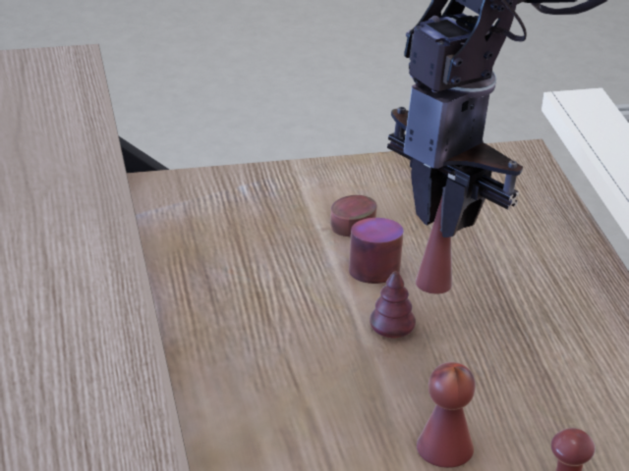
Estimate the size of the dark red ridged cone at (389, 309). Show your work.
Actual span ≈ 4.0 cm
Opposite edges: (383, 286), (397, 337)
Apparent span = √((397 - 383)² + (337 - 286)²) = 53 px
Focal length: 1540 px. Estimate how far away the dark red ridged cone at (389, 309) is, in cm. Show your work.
Depth = focal length · actual span / apparent span = 1540 · 4.0 / 53 = 116.2 cm
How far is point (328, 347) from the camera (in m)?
1.151
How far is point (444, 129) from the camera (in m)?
0.939
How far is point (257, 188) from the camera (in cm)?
132.7
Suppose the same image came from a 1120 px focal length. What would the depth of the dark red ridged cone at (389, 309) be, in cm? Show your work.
Depth = focal length · actual span / apparent span = 1120 · 4.0 / 53 = 84.5 cm
